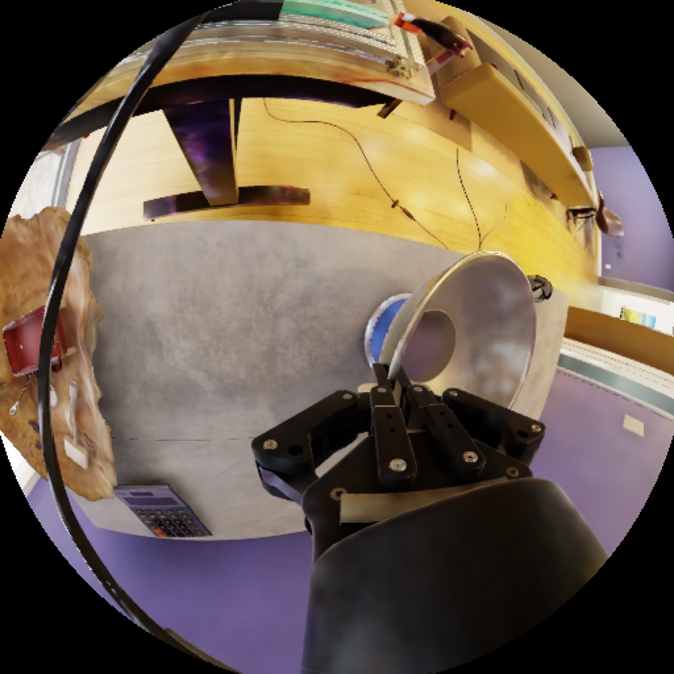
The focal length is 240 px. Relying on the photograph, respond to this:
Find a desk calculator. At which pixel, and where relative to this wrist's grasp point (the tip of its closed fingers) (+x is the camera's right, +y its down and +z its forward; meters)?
(165, 504), offset (-0.254, 0.187, 0.033)

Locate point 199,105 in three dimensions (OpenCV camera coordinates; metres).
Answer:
(-0.188, -0.315, 0.181)

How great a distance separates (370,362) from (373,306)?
0.061 meters

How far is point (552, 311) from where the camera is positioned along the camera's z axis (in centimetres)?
44.3

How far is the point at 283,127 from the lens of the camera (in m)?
0.750

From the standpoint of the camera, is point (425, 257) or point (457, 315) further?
point (425, 257)

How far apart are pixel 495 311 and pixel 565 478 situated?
580 millimetres

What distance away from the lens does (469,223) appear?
1.210 metres

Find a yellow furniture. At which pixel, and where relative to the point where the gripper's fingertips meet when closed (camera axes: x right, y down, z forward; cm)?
(469, 100), offset (72.1, -137.7, 58.1)

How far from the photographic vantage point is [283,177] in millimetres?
823

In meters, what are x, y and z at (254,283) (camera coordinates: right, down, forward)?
(-0.074, -0.048, 0.205)

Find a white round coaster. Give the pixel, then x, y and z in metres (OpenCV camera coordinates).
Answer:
(366, 349), at (0.031, 0.013, 0.254)

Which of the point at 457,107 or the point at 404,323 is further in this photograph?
the point at 457,107

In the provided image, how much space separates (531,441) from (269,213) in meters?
1.004

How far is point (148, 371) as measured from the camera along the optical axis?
18.4cm

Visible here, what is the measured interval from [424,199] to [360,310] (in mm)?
1157

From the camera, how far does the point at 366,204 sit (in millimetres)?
974

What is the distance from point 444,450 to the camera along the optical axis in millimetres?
73

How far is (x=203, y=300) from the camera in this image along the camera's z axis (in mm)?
192

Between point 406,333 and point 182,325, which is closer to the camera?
point 406,333
